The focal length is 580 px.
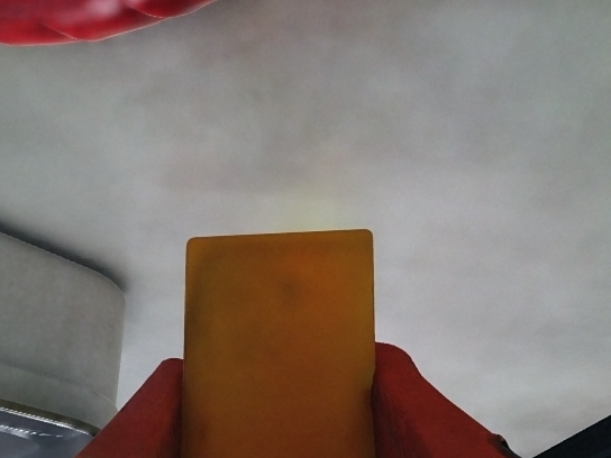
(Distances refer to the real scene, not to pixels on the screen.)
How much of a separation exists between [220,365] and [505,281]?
6.02 inches

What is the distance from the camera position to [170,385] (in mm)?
101

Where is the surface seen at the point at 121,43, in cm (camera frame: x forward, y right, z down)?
(13.9, -4.5, -4.5)

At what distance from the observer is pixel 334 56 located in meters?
0.140

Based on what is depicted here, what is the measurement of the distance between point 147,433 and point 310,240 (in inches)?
1.70

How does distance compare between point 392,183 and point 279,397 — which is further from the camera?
point 392,183

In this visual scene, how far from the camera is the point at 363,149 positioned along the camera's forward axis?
6.56 inches

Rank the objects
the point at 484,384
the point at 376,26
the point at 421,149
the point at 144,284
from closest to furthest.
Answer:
the point at 376,26
the point at 421,149
the point at 144,284
the point at 484,384

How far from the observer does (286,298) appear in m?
0.104

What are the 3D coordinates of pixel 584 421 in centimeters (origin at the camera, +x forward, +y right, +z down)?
(35.7, 17.0, 11.8)

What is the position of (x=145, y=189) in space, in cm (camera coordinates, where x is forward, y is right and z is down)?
(18.5, -5.2, -1.3)

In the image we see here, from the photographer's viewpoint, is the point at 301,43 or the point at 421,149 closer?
the point at 301,43

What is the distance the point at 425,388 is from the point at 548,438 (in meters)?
0.347

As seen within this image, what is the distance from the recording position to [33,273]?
202 mm

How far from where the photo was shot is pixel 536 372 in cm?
29.6

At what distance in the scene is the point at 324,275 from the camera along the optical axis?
0.106 metres

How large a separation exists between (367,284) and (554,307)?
0.162m

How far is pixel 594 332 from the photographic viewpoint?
0.257 meters

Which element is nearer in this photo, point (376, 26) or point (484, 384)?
point (376, 26)

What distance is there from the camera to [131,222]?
0.202m

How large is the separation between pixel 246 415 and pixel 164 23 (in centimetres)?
9.0

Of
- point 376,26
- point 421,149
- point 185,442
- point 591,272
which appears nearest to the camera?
point 185,442

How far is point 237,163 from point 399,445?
0.107 metres
